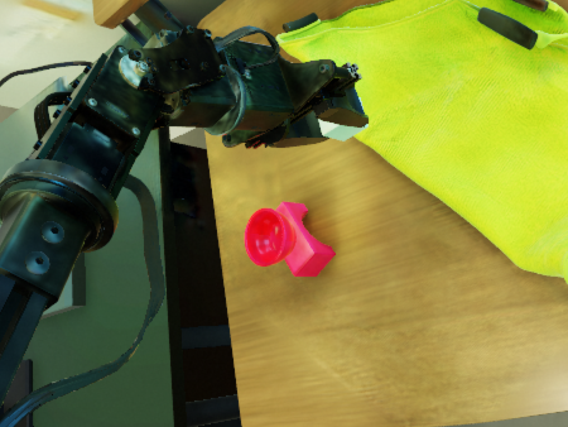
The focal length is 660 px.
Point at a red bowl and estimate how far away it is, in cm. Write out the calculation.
Location: (265, 228)
Edges: (270, 208), (270, 265)
Size in pixels = 265 − 208 = 57 px
Actual size ≈ 4.5 cm
Depth = focal length × actual size ÷ size in pixels = 660 × 4.5 ÷ 57 = 52.1 cm
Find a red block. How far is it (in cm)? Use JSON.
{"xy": [306, 258], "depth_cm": 53.6}
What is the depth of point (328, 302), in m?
0.551
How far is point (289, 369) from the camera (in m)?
0.573
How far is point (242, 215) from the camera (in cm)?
63.5
